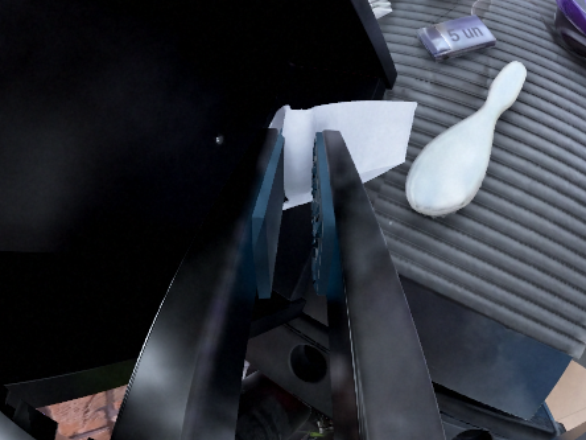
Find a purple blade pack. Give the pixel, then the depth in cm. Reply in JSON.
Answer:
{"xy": [441, 42], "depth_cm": 15.1}

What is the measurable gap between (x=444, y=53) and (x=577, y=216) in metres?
0.15

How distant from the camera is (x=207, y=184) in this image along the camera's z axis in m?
0.20

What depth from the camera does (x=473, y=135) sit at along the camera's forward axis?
0.13 metres

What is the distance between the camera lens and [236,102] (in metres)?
0.18

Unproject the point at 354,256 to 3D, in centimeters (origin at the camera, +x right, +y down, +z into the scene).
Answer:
(0.8, 0.5, 3.6)

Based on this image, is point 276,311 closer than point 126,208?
No

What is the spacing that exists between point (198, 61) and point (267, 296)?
0.16 meters

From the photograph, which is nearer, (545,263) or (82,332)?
(82,332)

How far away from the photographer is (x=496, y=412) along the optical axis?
0.14 m

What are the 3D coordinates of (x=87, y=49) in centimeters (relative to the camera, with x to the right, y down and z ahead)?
(-10.3, -8.4, 9.0)

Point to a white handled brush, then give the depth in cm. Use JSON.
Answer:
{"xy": [458, 152], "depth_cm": 13.3}

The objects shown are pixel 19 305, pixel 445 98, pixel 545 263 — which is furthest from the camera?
pixel 445 98

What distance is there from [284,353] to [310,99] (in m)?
0.22

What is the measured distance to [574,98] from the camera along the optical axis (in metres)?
0.11

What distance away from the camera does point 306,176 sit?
0.08 metres

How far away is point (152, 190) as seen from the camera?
0.16 m

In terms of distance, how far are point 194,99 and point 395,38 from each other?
165 mm

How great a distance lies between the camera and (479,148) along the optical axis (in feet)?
0.42
